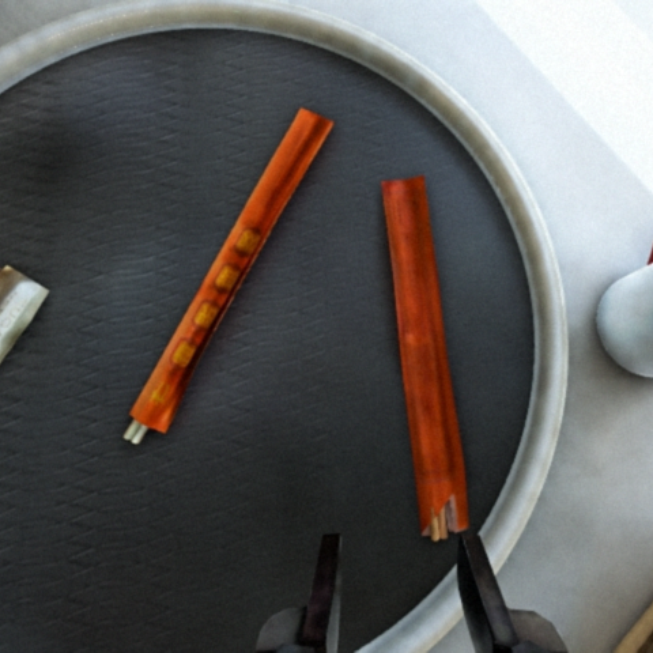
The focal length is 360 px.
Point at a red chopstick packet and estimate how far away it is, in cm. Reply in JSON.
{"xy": [421, 289], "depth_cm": 22.7}
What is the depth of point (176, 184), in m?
0.237
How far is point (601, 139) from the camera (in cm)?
27.2
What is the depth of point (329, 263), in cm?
23.2
